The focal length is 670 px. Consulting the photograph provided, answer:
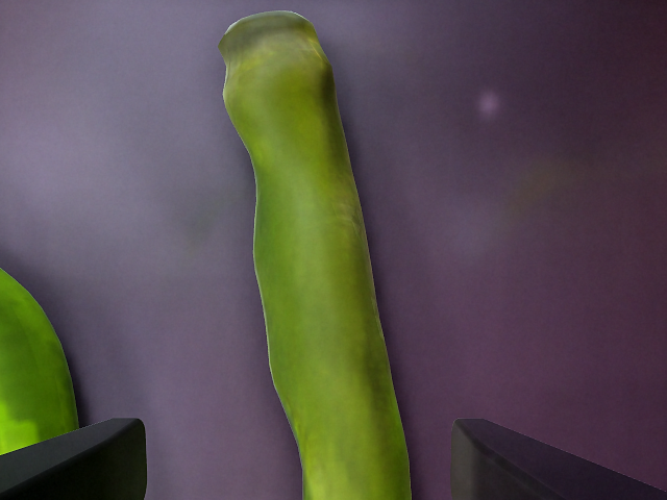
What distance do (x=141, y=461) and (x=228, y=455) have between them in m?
0.074

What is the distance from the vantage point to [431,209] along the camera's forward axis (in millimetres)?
180

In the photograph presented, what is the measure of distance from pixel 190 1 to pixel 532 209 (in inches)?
4.66

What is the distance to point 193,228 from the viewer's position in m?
0.179

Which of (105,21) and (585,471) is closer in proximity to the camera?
(585,471)

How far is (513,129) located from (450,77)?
0.024 metres

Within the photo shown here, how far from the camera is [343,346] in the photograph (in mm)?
142

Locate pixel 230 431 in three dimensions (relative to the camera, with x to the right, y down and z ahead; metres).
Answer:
(-0.025, 0.044, 0.161)

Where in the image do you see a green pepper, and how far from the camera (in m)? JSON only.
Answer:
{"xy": [303, 329], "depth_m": 0.145}

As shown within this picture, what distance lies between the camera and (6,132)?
18.8cm

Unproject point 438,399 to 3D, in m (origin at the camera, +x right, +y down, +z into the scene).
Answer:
(0.026, 0.036, 0.164)

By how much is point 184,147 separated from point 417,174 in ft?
0.213

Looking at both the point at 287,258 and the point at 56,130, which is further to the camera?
the point at 56,130

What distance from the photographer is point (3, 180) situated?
7.22 inches

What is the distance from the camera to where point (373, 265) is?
0.574 feet

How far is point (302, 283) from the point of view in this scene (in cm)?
14.7

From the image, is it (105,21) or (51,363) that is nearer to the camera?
(51,363)

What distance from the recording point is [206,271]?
0.175 meters
